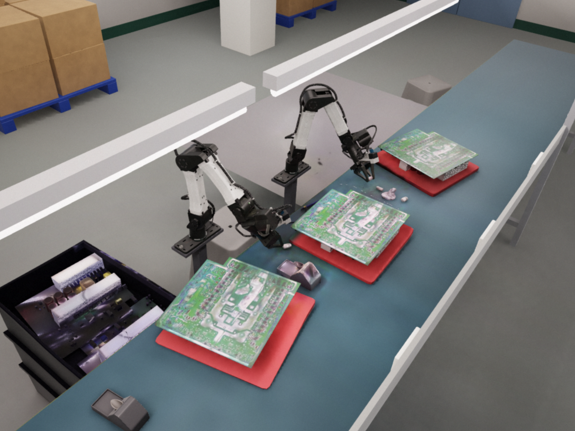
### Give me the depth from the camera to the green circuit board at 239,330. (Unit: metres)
1.53

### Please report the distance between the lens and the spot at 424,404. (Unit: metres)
2.29

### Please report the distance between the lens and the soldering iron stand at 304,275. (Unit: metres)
1.76

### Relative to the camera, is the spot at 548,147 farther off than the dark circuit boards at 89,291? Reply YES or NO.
YES.

